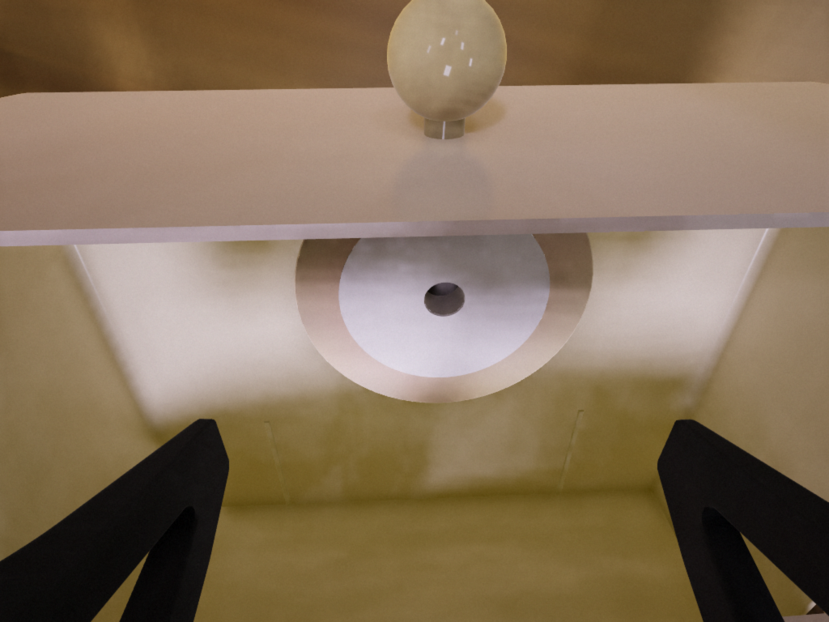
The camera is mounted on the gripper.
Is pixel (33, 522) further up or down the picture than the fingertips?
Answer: down
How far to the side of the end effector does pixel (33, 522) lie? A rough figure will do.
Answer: 4 in to the left
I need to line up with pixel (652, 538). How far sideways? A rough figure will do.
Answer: 4 in to the right
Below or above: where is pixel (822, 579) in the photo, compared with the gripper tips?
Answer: below
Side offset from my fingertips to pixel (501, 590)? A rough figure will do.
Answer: 1 in to the right
